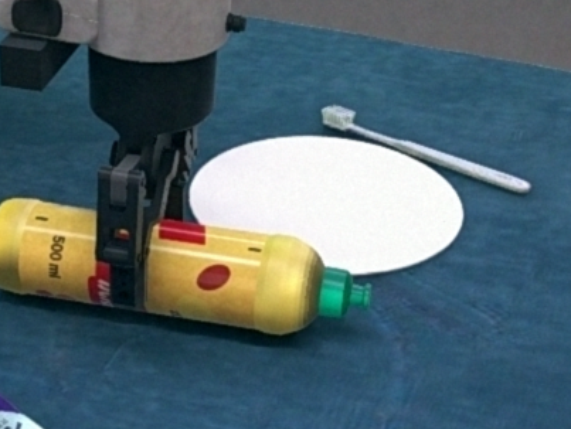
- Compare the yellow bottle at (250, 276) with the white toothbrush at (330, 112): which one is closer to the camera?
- the yellow bottle
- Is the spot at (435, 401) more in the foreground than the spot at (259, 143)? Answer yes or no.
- yes
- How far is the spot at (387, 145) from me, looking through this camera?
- 1068 millimeters
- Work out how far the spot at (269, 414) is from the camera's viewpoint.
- 759 millimeters
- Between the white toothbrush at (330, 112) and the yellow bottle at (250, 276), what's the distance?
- 315 millimeters
